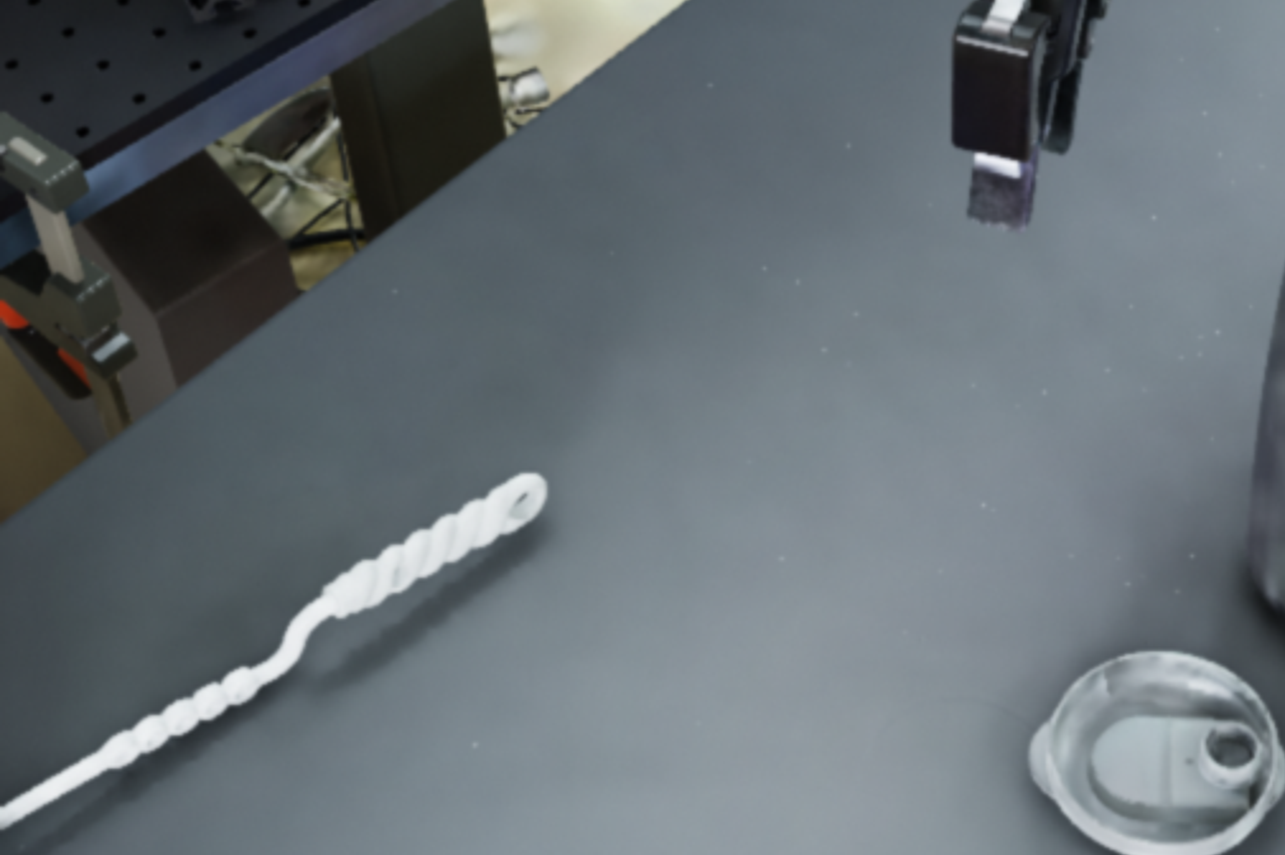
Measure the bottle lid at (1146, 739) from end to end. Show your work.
Actual span ≈ 8.8 cm
Edge pixels: (1083, 676), (1244, 837)
Span in the image = sqrt((1244 - 1083)^2 + (837 - 676)^2) = 228 px
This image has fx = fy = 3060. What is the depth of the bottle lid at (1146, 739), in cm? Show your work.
Depth = focal length * actual span / span in the image = 3060 * 8.8 / 228 = 118.1 cm
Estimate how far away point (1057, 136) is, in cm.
111.1
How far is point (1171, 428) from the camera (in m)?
1.28
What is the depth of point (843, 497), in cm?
125.9
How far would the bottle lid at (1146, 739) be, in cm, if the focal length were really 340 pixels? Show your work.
Depth = focal length * actual span / span in the image = 340 * 8.8 / 228 = 13.1 cm
